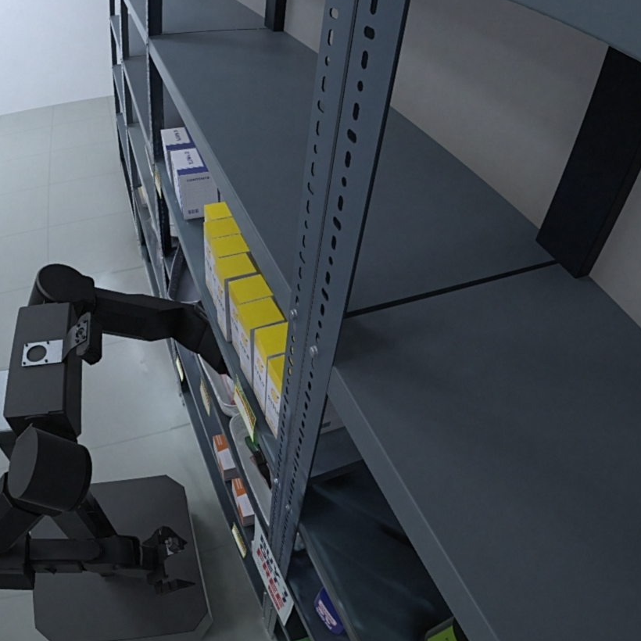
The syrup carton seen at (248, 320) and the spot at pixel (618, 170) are 58.2 centimetres apart.
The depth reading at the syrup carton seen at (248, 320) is 81.4 centimetres.
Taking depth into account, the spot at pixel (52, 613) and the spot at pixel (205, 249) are 135.4 centimetres apart.
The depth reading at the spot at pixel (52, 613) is 135.5 centimetres.
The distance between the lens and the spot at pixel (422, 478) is 39.9 centimetres.
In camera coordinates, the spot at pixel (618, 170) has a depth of 51.1 centimetres.
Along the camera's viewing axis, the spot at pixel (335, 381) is 47.6 centimetres out.
